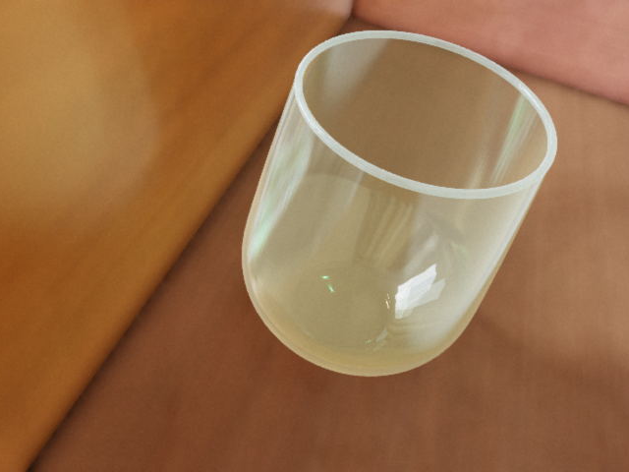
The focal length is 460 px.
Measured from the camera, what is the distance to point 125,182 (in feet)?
0.465

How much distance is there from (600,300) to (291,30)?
0.211 meters

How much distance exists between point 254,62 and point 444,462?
18.5 centimetres

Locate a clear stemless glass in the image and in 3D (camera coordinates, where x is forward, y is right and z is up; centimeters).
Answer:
(407, 265), at (11.6, 2.3, -0.7)

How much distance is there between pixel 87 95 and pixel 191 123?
6.3 cm

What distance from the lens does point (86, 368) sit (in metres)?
0.163

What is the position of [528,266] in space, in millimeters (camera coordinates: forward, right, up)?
(244, 110, -16)

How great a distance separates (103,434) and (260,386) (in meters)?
0.058

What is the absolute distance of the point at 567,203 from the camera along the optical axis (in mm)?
282

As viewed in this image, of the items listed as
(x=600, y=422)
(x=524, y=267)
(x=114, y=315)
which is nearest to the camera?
(x=114, y=315)

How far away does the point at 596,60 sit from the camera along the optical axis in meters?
0.353

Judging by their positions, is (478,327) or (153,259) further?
(478,327)

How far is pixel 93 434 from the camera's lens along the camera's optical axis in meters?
0.159

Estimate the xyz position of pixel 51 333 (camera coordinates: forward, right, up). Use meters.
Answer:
(0.133, -0.078, -0.029)

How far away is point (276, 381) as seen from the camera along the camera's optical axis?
0.182m

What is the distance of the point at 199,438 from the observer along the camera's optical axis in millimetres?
164

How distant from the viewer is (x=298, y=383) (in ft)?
0.601

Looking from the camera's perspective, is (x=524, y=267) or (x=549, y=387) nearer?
(x=549, y=387)
